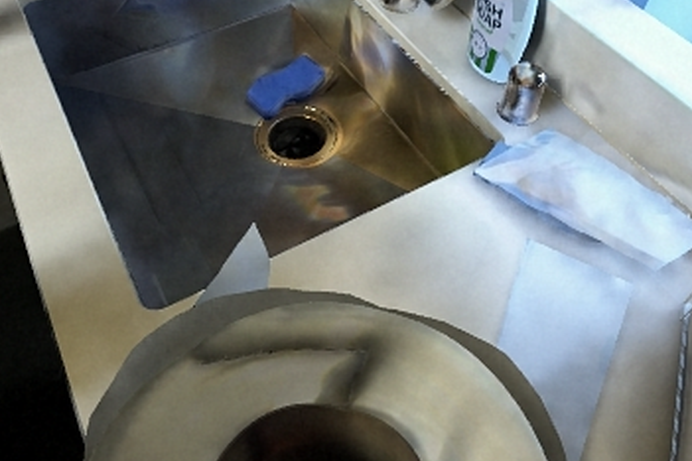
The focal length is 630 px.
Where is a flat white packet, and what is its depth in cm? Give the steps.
Position in the image: (608, 201)
Edge pixels: (497, 142), (681, 255)
Size in the image = √((681 − 497)² + (255 − 142)²) = 216 px
Actual size ≈ 21.4 cm
Depth = focal length × actual size ÷ size in the image = 630 × 21.4 ÷ 216 = 62.4 cm
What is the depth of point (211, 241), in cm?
81.0
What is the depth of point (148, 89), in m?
0.985
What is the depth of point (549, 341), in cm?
54.6
